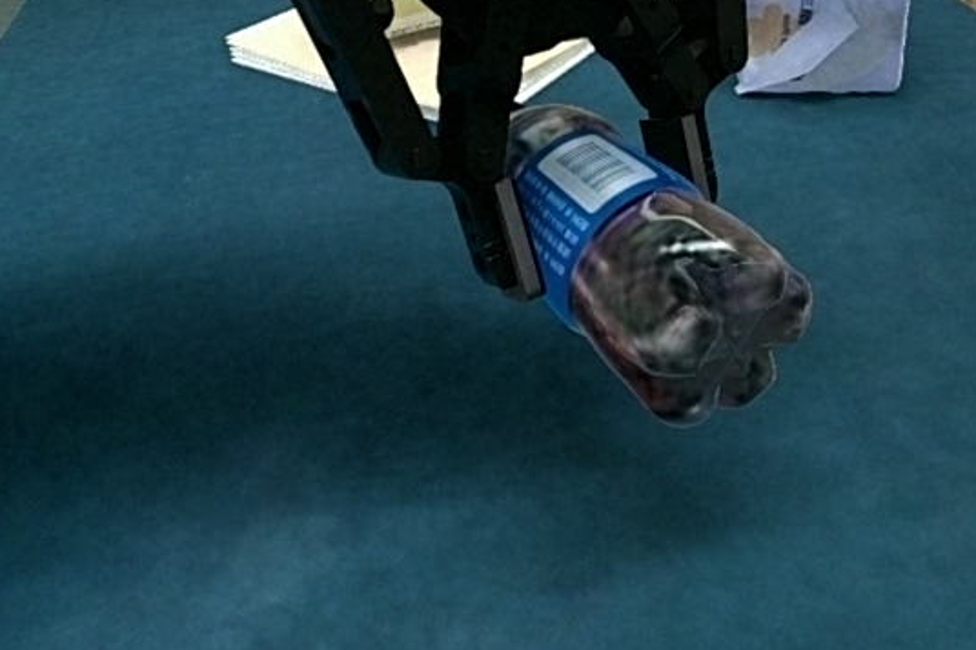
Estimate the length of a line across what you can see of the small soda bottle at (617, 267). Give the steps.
Physical size ≈ 5.6 cm
Endpoints: (564, 321), (697, 188)
Apparent size = √((697 - 564)² + (321 - 188)²) = 188 px
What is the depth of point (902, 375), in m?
0.35
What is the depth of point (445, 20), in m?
0.24
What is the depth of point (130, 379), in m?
0.36
